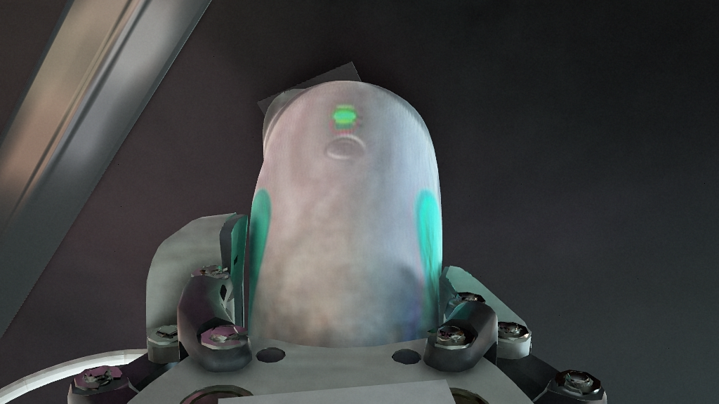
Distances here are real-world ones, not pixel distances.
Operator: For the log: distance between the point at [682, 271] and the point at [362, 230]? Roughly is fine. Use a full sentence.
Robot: The estimated distance from the point at [362, 230] to the point at [682, 271] is 20 cm.
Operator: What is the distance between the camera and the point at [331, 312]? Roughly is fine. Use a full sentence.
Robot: Measured from the camera, the point at [331, 312] is 15 cm away.
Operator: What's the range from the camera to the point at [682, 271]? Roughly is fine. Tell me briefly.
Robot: The depth of the point at [682, 271] is 29 cm.
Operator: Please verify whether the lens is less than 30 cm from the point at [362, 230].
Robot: Yes
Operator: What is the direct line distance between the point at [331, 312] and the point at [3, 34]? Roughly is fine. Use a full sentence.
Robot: The point at [331, 312] and the point at [3, 34] sit about 17 cm from each other.
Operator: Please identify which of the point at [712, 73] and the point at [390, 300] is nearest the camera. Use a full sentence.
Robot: Of the point at [712, 73] and the point at [390, 300], the camera is closer to the point at [390, 300].
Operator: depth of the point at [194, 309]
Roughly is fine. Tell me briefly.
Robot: The point at [194, 309] is at a depth of 13 cm.
